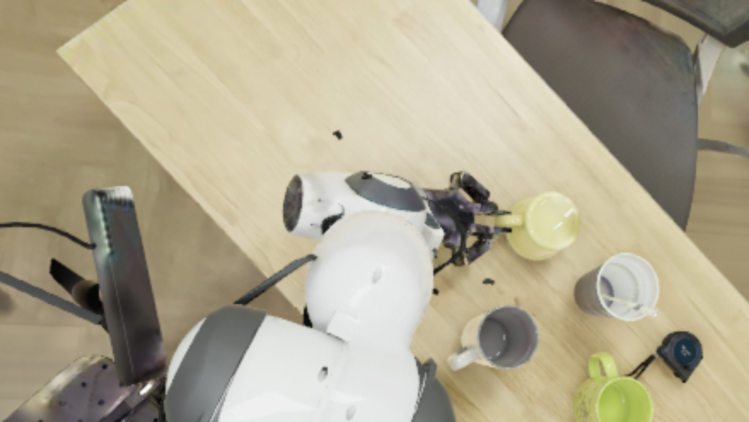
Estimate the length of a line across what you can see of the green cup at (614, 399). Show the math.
Real size ≈ 11.5 cm
Endpoints: (580, 385), (652, 415)
Size in pixels = √((652 − 580)² + (415 − 385)²) = 78 px
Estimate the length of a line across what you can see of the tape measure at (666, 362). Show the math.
Real size ≈ 6.7 cm
Endpoints: (655, 350), (684, 382)
Size in pixels = √((684 − 655)² + (382 − 350)²) = 43 px
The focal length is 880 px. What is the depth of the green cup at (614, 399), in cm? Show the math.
Depth = focal length × real size ÷ size in pixels = 880 × 11.5 ÷ 78 = 129.7 cm
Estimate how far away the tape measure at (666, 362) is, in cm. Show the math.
Depth = focal length × real size ÷ size in pixels = 880 × 6.7 ÷ 43 = 137.1 cm
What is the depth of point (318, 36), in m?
1.305
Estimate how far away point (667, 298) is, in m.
1.364
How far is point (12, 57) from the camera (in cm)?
182.5
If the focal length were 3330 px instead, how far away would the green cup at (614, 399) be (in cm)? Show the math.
Depth = focal length × real size ÷ size in pixels = 3330 × 11.5 ÷ 78 = 491.0 cm
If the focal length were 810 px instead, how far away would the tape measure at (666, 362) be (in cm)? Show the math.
Depth = focal length × real size ÷ size in pixels = 810 × 6.7 ÷ 43 = 126.2 cm
